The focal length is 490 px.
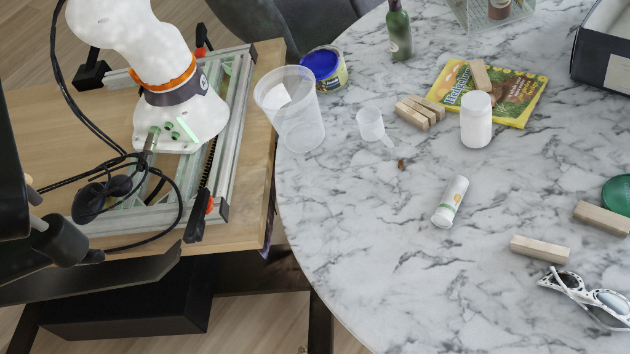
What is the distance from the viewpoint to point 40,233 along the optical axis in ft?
1.03

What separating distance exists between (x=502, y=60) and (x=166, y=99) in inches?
26.17

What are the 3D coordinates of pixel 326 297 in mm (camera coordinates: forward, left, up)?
(770, -19, -189)

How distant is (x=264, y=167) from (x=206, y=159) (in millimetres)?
144

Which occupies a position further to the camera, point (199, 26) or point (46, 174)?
point (199, 26)

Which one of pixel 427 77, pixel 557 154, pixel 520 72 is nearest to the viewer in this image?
pixel 557 154

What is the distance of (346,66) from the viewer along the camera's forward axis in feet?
3.56

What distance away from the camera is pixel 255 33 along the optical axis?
1.49 metres

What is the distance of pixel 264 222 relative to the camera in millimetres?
948

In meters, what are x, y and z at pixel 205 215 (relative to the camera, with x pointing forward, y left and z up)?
(0.923, 0.205, -0.072)

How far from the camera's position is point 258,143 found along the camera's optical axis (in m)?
1.05

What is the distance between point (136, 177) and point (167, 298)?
540 millimetres

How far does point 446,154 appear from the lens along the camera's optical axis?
0.87 meters

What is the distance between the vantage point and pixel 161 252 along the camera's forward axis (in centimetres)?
95.4

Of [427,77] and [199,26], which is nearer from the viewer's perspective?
[427,77]

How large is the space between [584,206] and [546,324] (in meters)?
0.19

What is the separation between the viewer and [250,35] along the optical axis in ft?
5.02
